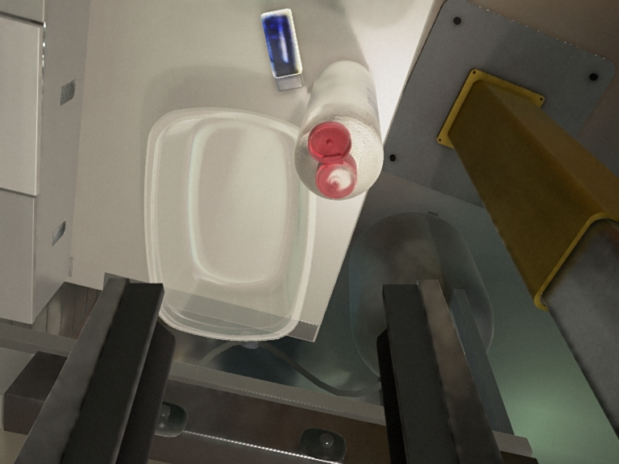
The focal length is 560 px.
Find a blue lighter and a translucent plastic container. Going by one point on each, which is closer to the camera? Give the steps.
Blue lighter: at (288, 75), depth ≈ 54.7 cm
Translucent plastic container: at (216, 251), depth ≈ 65.7 cm
Comparison: 54.7 < 65.7
Closer to the camera: blue lighter
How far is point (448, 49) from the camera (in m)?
1.306
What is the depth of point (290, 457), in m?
0.695
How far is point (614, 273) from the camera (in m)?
0.641
